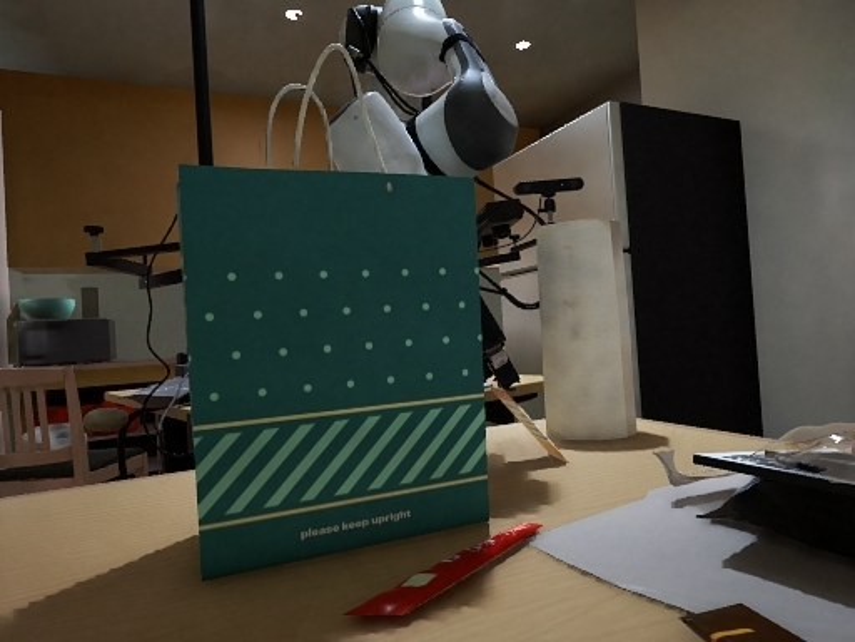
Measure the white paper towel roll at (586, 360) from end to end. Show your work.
Physical size ≈ 28.1 cm
Endpoints: (576, 220), (592, 439)
Size in pixels = √((592 − 576)² + (439 − 220)²) = 220 px
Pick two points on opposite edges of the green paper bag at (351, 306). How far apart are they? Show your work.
Physical size ≈ 20.9 cm
Endpoints: (184, 318), (479, 298)
Size in pixels = √((479 − 184)² + (318 − 298)²) = 296 px
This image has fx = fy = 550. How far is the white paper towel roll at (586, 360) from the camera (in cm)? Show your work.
Depth = focal length × physical size ÷ size in pixels = 550 × 28.1 ÷ 220 = 70.2 cm
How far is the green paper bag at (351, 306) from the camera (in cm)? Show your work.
Depth = focal length × physical size ÷ size in pixels = 550 × 20.9 ÷ 296 = 38.8 cm
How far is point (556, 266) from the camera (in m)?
0.719
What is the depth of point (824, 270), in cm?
192.5
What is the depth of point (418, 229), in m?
0.409
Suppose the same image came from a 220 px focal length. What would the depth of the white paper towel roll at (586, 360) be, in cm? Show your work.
Depth = focal length × physical size ÷ size in pixels = 220 × 28.1 ÷ 220 = 28.1 cm
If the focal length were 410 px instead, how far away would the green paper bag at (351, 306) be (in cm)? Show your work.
Depth = focal length × physical size ÷ size in pixels = 410 × 20.9 ÷ 296 = 28.9 cm
